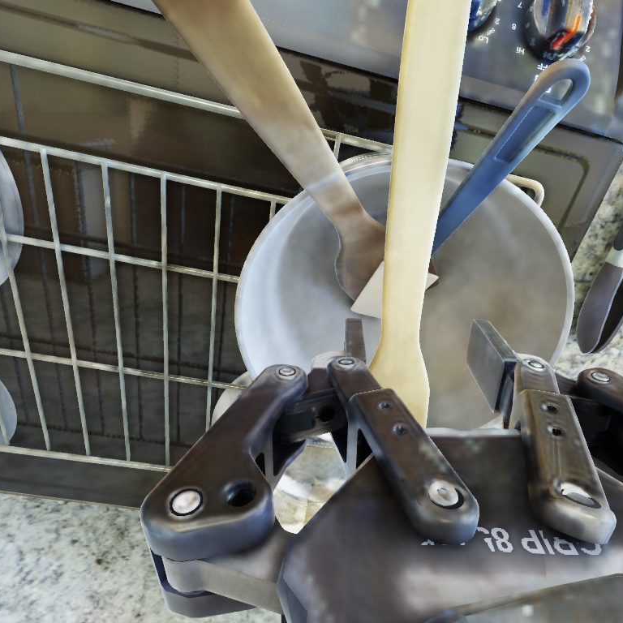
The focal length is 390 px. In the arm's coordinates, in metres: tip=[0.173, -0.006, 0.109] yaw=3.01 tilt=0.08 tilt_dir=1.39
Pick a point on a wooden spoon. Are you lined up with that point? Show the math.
Wooden spoon: pixel (438, 66)
Where the gripper would land: (402, 291)
Offset right in the image ≈ 0.004 m
Offset up in the image ≈ 0.104 m
Image right, in the arm's axes = (cos(yaw), sin(yaw)) = (cos(3.01), sin(3.01)) = (-0.991, 0.131)
Image up, in the arm's axes = (-sin(yaw), cos(yaw)) = (-0.131, -0.991)
Move = offset right · image right + offset up · image up = 0.004 · (-0.991, 0.131) + 0.104 · (-0.131, -0.991) = (-0.018, -0.103) m
Target = tip + move = (0.173, -0.006) + (-0.018, -0.103) = (0.155, -0.109) m
Length of the move = √((-0.018)² + (-0.103)²) = 0.105 m
Lined up (within 0.02 m)? 0.105 ≥ 0.02, so no
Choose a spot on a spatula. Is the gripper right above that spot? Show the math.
Spatula: pixel (480, 178)
Where the gripper would land: (402, 291)
Offset right in the image ≈ 0.030 m
Offset up in the image ≈ 0.061 m
Image right, in the arm's axes = (cos(yaw), sin(yaw)) = (cos(3.01), sin(3.01)) = (-0.991, 0.131)
Image up, in the arm's axes = (-sin(yaw), cos(yaw)) = (-0.131, -0.991)
Move = offset right · image right + offset up · image up = 0.030 · (-0.991, 0.131) + 0.061 · (-0.131, -0.991) = (-0.038, -0.057) m
Target = tip + move = (0.173, -0.006) + (-0.038, -0.057) = (0.135, -0.063) m
Length of the move = √((-0.038)² + (-0.057)²) = 0.069 m
Lined up (within 0.02 m)? 0.069 ≥ 0.02, so no
